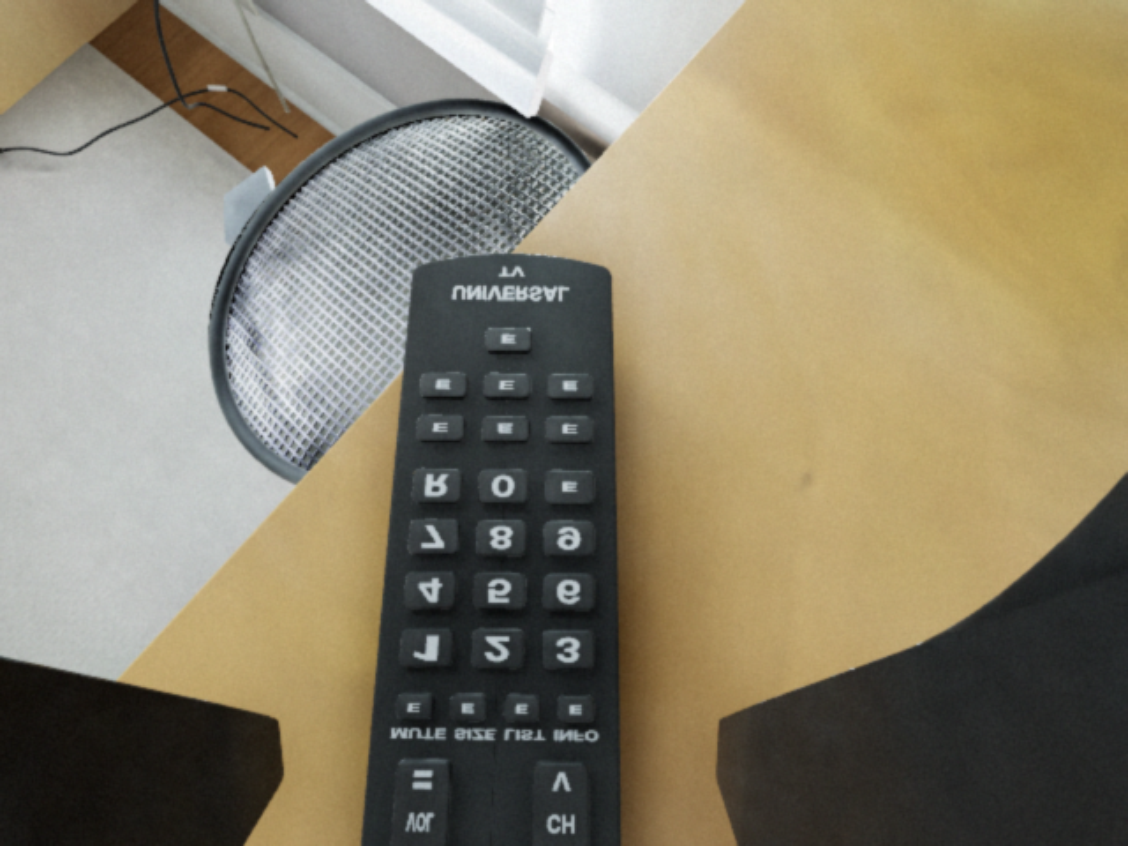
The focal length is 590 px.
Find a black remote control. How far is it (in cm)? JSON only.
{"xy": [534, 499], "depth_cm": 12.6}
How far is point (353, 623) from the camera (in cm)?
14.4
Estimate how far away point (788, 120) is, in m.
0.180
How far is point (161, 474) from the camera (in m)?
0.932
